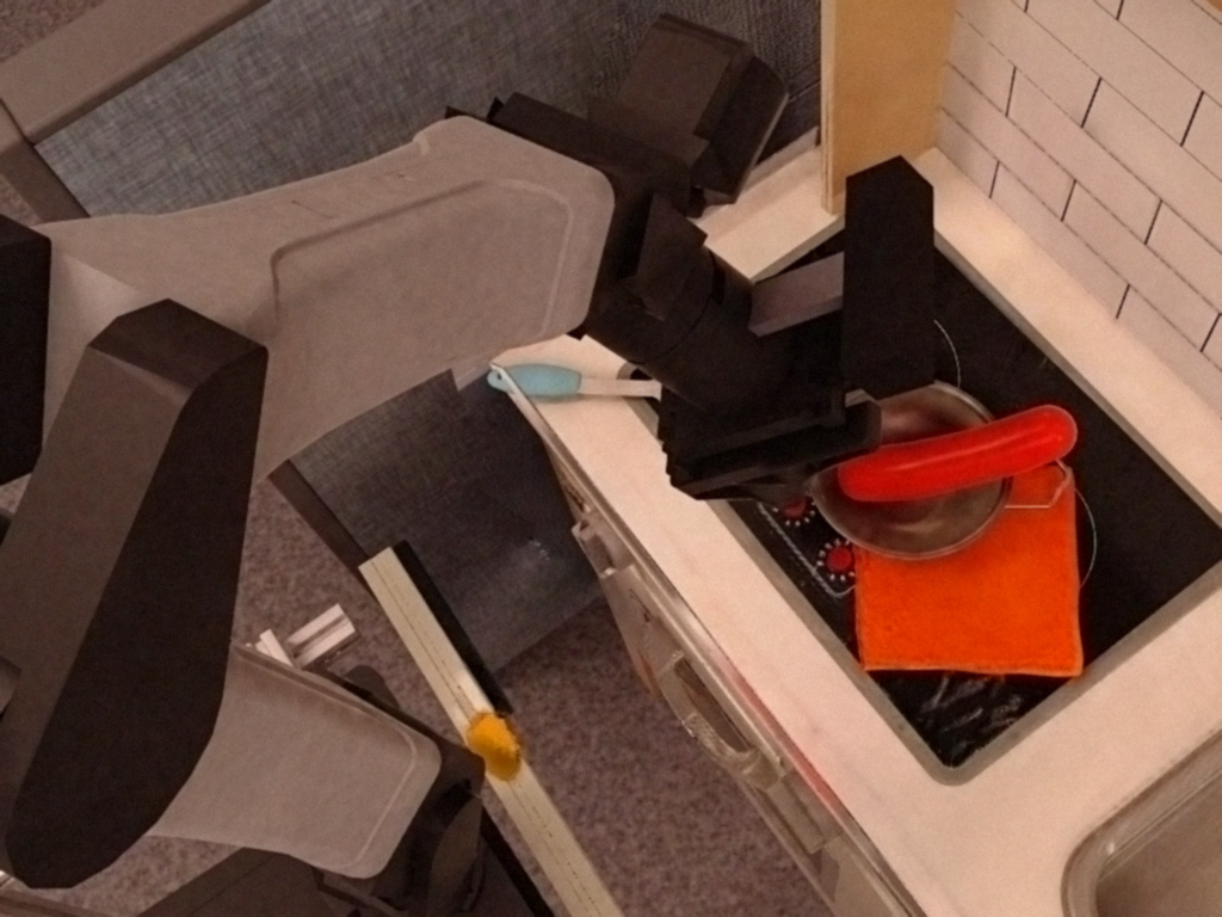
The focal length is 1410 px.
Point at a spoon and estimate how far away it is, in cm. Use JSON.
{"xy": [545, 385], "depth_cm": 76.1}
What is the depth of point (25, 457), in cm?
32.7
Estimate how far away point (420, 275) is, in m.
0.371
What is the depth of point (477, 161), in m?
0.418
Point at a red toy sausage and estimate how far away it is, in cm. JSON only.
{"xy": [1041, 445], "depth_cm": 64.9}
